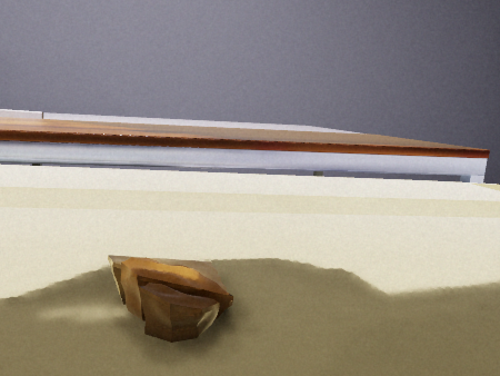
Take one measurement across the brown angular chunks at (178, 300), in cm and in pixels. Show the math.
Real span ≈ 2.6 cm
Opposite edges: (121, 297), (231, 304)
Span in the image = √((231 - 121)² + (304 - 297)²) = 110 px
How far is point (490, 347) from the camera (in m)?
0.092
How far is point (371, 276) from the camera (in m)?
0.129
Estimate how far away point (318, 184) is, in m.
0.299
